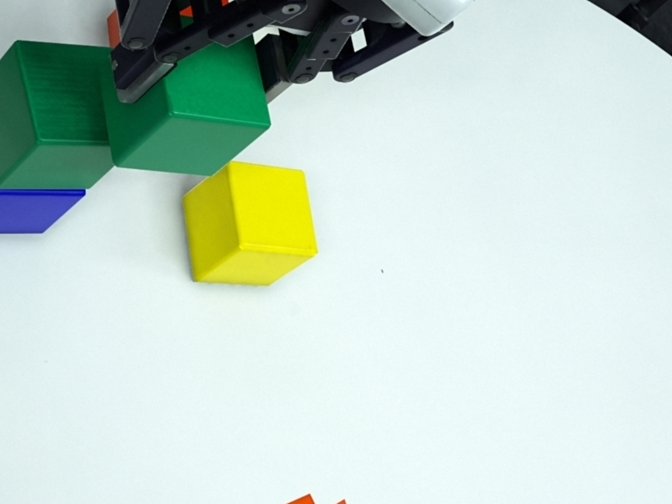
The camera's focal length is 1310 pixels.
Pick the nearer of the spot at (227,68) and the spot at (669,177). the spot at (227,68)
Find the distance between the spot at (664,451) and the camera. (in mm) 881mm
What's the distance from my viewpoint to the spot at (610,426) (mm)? 857mm
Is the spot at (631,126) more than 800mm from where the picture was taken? yep
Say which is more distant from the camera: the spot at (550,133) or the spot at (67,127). the spot at (550,133)
